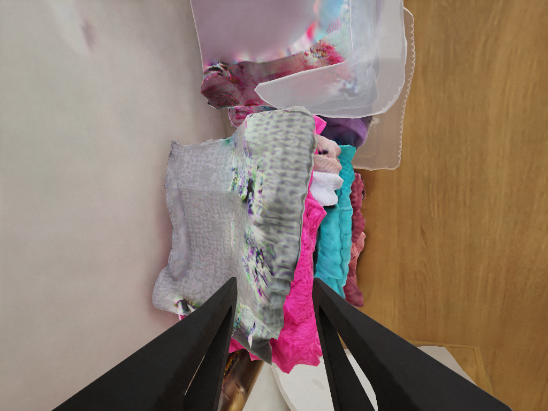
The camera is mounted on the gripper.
The depth of the surface at (269, 265) is 10 cm.
The estimated depth of the folded grey garment at (262, 182) from the camera is 11 cm.
The z-distance from the camera to the surface at (259, 26) is 17 cm.
Between the surface at (343, 352) and the surface at (167, 358), the greater distance from the camera belongs to the surface at (343, 352).
